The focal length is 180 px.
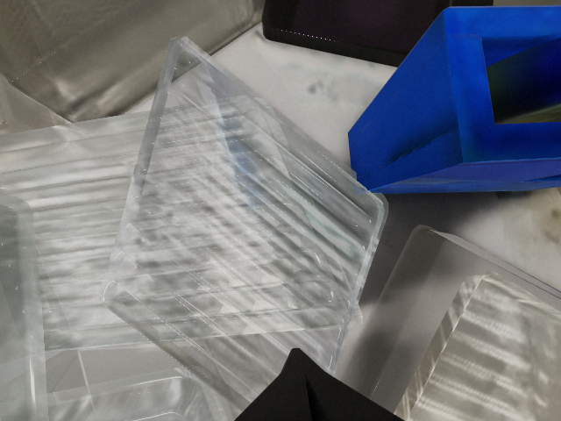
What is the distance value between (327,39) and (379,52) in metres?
0.04

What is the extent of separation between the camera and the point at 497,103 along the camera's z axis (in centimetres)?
6.1

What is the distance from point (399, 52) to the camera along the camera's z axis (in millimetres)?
129

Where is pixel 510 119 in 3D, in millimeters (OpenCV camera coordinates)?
(81, -32, 63)

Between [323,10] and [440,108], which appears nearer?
[440,108]

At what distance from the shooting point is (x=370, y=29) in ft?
0.43

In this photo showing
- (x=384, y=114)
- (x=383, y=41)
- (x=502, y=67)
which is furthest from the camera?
(x=383, y=41)

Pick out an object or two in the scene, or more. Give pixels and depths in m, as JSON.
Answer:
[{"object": "clear tray", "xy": [195, 151], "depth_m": 0.108}]

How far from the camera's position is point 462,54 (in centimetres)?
5.1

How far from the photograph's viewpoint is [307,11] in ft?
0.44

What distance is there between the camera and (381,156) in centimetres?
8.9

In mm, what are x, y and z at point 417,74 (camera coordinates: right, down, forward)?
(49, -48, 64)

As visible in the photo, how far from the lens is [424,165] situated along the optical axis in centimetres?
6.2

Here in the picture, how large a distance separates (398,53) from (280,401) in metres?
0.20

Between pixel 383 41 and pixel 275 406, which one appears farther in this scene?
pixel 383 41

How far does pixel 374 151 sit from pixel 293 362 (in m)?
0.10

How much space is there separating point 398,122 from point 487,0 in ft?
0.55

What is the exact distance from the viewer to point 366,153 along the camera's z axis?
0.10 m
